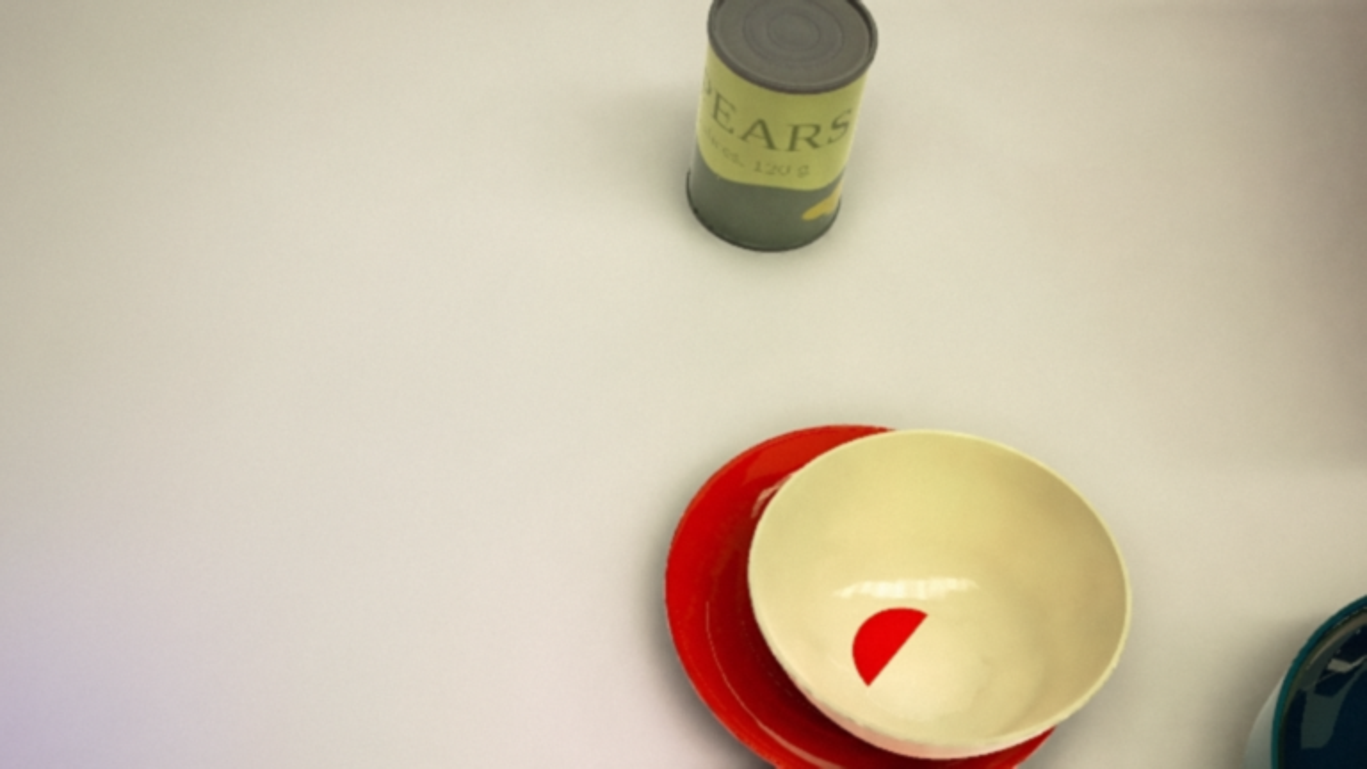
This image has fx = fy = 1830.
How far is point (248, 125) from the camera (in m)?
0.51
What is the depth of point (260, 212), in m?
0.49
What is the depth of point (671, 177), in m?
0.51
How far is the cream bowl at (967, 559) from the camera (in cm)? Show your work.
True size ~ 7.7 cm
Edge pixels: (843, 444), (1037, 734)
Size in pixels = sqrt((1037 - 843)**2 + (734 - 444)**2) = 349 px
Depth = focal length * true size / size in pixels = 1830 * 7.7 / 349 = 40.4 cm
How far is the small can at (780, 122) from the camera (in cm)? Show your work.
True size ~ 4.1 cm
Edge pixels: (697, 111), (854, 132)
Size in pixels = sqrt((854 - 697)**2 + (132 - 111)**2) = 158 px
Depth = focal length * true size / size in pixels = 1830 * 4.1 / 158 = 47.5 cm
